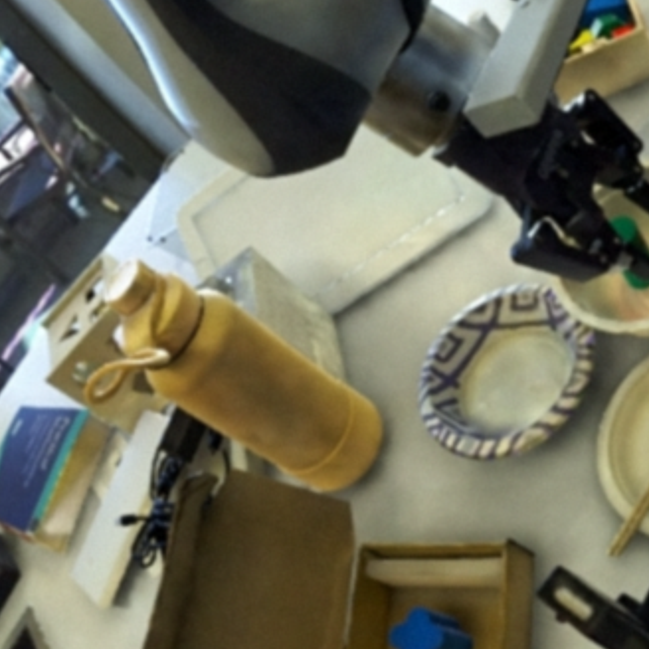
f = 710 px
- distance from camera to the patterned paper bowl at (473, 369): 58.9 centimeters
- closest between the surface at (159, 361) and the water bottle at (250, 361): the surface at (159, 361)
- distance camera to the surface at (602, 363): 51.4 centimeters
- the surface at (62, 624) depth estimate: 77.7 centimeters
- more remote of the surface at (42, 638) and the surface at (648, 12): the surface at (42, 638)
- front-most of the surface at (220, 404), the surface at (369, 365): the surface at (220, 404)
